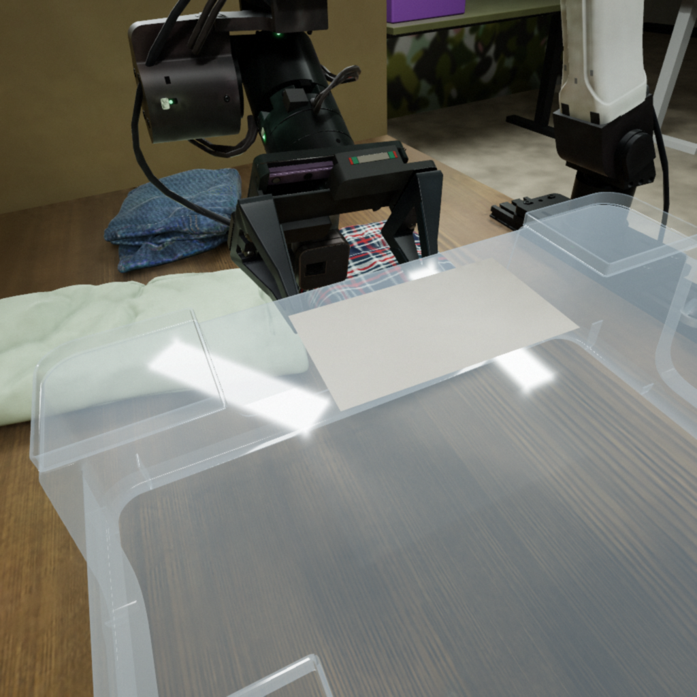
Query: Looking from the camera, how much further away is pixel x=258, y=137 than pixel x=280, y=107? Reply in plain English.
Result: In this image, pixel x=258, y=137 is behind pixel x=280, y=107 by roughly 59.1 centimetres.
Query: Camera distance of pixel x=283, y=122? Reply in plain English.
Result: The estimated depth of pixel x=283, y=122 from the camera is 32.0 centimetres.
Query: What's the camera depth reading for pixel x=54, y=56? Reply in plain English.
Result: The distance between the lens and pixel x=54, y=56 is 72.9 centimetres.
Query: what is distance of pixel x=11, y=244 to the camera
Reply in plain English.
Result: The scene depth at pixel x=11, y=244 is 72.2 centimetres.
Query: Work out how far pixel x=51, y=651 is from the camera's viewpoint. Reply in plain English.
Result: The photo places pixel x=51, y=651 at a depth of 29.4 centimetres.
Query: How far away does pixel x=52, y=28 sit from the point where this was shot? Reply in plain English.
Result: The scene depth at pixel x=52, y=28 is 71.1 centimetres.
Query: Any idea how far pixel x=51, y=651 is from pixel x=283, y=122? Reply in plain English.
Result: The real-world distance between pixel x=51, y=651 and pixel x=283, y=122 is approximately 35.1 centimetres.
